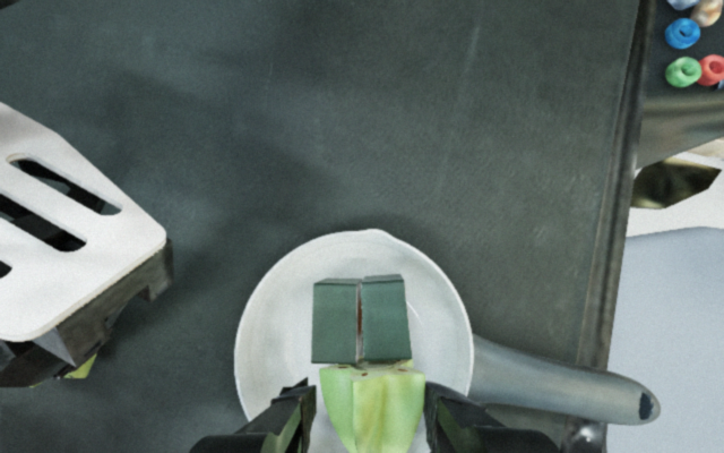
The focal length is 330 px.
How far is the blue ring @ column 692, row 36 from where the picture was taken? (in cm) Just the number. -> 39.2
How far is the green ring @ column 692, row 73 from where the picture was taken? (in cm) Just the number. -> 38.6
How far is the sushi slice @ column 338, row 326 from where the picture was taken? (in cm) Just the number. -> 15.2
